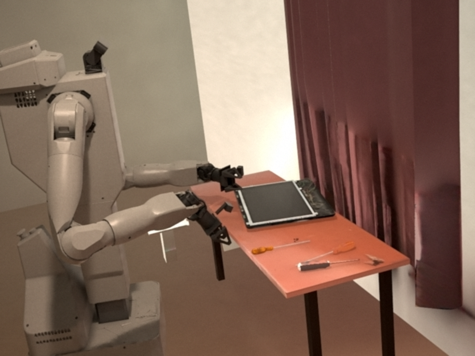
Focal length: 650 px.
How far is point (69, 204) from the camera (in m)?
2.068
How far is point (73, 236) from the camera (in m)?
2.034
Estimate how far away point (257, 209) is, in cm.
277.7
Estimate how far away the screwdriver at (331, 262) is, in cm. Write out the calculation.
Real span ≈ 21.9 cm
Edges: (297, 267), (359, 259)
Apparent span = √((359 − 297)² + (267 − 259)²) = 63 px
Depth = focal length × real span / apparent span = 650 × 21.9 / 63 = 226.0 cm
